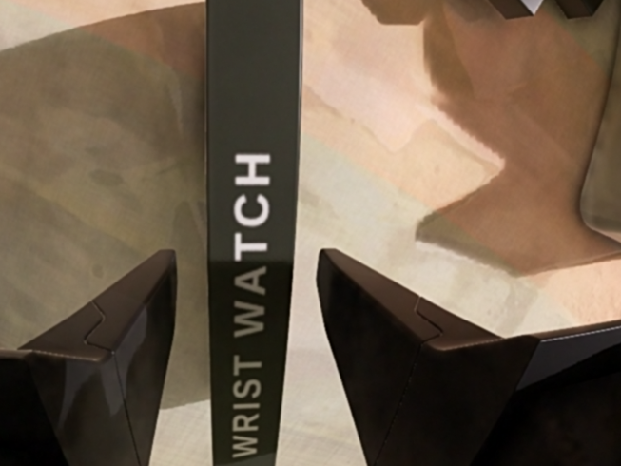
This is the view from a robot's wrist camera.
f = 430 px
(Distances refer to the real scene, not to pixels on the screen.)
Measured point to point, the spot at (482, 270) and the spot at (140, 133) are 19.5 centimetres apart.
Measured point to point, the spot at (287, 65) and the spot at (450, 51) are 14.9 centimetres apart.
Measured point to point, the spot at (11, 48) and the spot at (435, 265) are 23.7 centimetres apart.
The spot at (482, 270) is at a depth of 23.7 centimetres.
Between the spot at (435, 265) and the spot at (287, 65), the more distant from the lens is the spot at (435, 265).
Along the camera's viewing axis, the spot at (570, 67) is 20.6 centimetres out.
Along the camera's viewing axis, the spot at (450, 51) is 20.1 centimetres out.
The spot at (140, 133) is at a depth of 17.1 centimetres.
